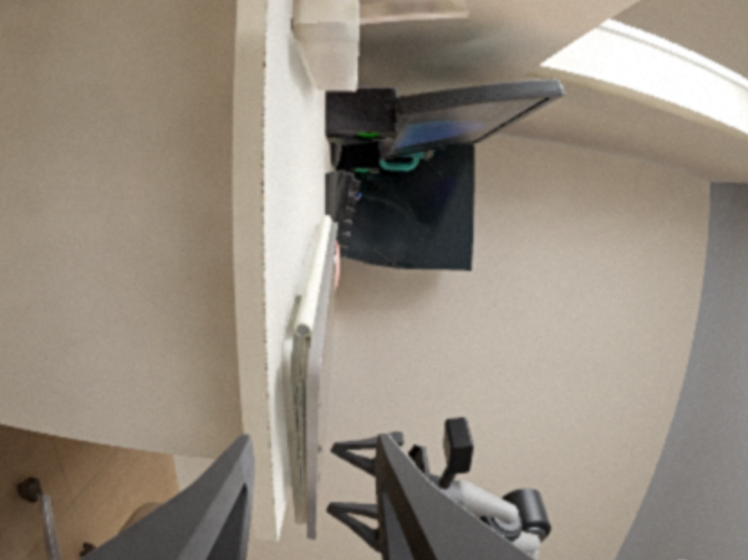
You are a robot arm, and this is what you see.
> Relative to the hand, does pixel (40, 55) fall on the left or right?
Left.
> aim check on the tablet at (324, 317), tolerance 1 centimetre
Nope.
> How far does the arm still need to advance before the fingertips are even with the tablet? A rough figure will do.
14 centimetres.
> How far is the white router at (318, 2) from the tool's pointing line, up or down, in the wrist camera image? A rough figure will do.
Up: 17 centimetres.
> Tell me the along-axis distance from the gripper's tips to the white router. A rough figure will do.
18 centimetres.
> up/down in my cam frame to face pixel (40, 55)
Up.
> Robot self-check: advance 10 centimetres in gripper direction; still short of pixel (40, 55)?
Yep.
